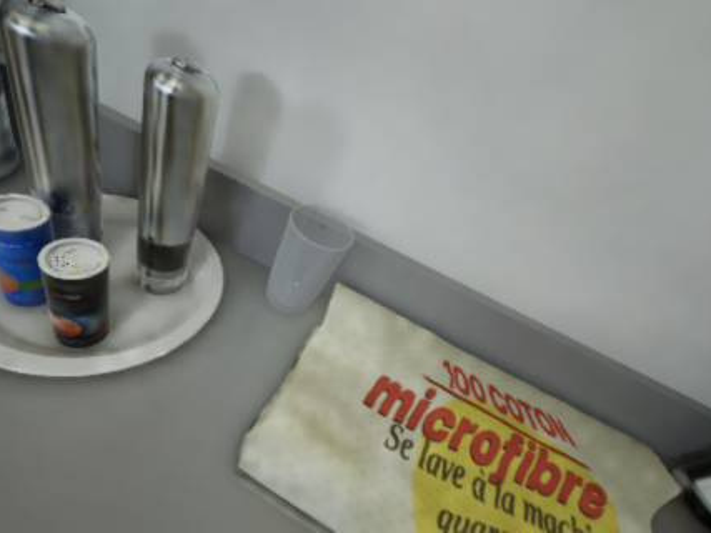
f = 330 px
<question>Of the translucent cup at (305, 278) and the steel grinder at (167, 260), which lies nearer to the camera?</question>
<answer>The nearer one is the steel grinder.</answer>
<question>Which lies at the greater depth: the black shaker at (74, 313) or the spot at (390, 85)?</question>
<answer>It's the spot at (390, 85).</answer>
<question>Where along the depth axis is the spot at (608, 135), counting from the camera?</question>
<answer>The camera is 313 mm from the spot at (608, 135).</answer>
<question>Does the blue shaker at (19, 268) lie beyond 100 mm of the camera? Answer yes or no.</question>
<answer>Yes.</answer>
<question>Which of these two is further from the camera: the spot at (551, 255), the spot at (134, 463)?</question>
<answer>Farther: the spot at (551, 255)</answer>
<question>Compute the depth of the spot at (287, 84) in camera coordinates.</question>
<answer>Its depth is about 319 mm.</answer>
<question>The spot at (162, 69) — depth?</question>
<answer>Looks like 206 mm.</answer>
